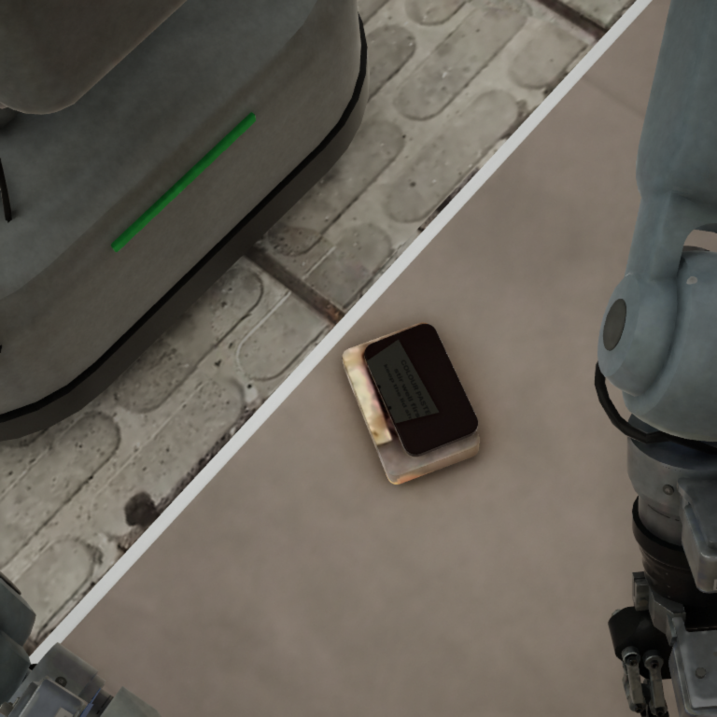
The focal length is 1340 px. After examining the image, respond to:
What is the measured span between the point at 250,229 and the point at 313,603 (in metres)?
0.396

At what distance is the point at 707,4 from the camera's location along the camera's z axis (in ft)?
2.100

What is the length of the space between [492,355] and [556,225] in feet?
0.396

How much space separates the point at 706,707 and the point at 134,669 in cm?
40.4

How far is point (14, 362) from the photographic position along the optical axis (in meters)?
1.052

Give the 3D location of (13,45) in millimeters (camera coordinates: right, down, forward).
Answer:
(-198, -179, 767)

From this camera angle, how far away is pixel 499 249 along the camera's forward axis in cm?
102.9

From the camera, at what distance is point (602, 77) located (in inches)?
42.74

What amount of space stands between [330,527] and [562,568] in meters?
0.165

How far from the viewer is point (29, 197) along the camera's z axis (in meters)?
1.010

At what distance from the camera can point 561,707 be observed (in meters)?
0.891

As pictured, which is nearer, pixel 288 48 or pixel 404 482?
pixel 404 482

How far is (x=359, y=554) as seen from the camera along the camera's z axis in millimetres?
941

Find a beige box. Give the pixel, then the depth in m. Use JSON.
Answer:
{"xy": [354, 362], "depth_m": 0.976}

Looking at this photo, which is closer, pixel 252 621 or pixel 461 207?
pixel 252 621

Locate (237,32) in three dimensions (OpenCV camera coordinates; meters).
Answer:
(-0.096, -0.259, 1.061)

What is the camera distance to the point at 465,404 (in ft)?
3.115

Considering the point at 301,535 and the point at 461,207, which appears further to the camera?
the point at 461,207
